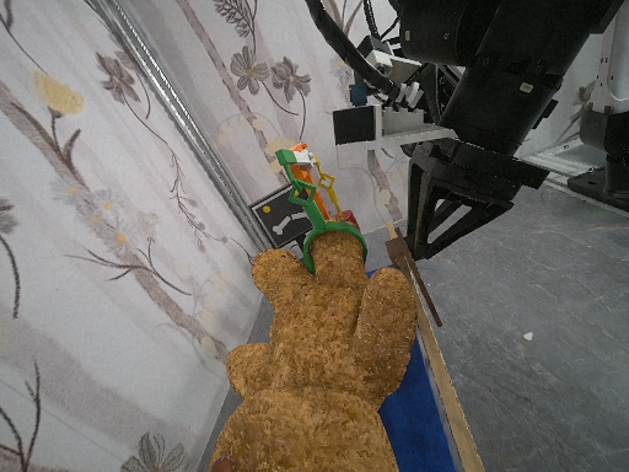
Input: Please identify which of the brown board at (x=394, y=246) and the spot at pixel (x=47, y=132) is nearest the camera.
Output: the brown board at (x=394, y=246)
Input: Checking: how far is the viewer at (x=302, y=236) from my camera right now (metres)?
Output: 0.692 m
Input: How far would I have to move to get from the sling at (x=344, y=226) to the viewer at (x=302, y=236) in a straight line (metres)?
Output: 0.397 m
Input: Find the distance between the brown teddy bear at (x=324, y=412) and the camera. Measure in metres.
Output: 0.164 m
